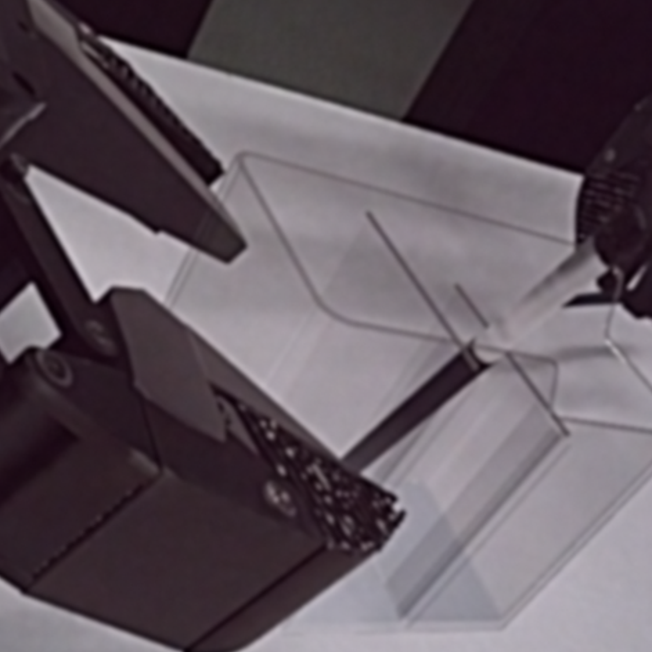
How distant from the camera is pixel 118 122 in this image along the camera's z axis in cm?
21.5

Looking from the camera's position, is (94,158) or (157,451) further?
(94,158)

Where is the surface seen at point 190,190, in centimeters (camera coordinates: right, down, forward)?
(-3.3, -3.3, 23.5)

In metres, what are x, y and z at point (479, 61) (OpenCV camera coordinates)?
(0.279, -0.481, 1.755)

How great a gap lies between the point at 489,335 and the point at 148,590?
10.2 centimetres

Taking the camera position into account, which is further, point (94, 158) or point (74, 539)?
point (94, 158)

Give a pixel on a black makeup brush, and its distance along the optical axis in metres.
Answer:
(615, 249), 0.174 metres

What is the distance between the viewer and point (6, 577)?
11.5 centimetres

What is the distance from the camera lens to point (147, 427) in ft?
0.382

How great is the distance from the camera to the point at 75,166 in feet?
0.717

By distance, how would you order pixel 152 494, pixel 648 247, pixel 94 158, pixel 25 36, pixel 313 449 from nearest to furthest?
pixel 152 494
pixel 25 36
pixel 313 449
pixel 94 158
pixel 648 247

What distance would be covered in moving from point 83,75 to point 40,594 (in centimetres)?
12.4

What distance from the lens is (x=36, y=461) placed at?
0.362ft

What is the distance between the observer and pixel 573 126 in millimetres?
2149

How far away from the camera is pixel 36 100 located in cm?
12.1

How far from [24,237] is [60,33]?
9.8 cm

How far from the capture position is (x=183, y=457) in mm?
118

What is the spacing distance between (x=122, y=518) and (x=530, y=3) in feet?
5.768
